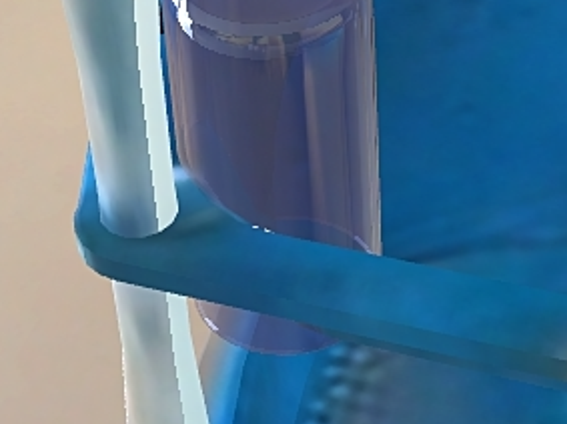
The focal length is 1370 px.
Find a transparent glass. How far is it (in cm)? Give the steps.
Position in the image: (243, 109)
Edges: (170, 95), (376, 87)
Size in pixels = √((376 - 170)² + (95 - 87)²) = 206 px
Physical size ≈ 6.3 cm
Depth = focal length · physical size / size in pixels = 1370 · 6.3 / 206 = 41.9 cm
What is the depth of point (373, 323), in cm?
39.5
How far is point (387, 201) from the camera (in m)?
0.53
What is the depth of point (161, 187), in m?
0.41
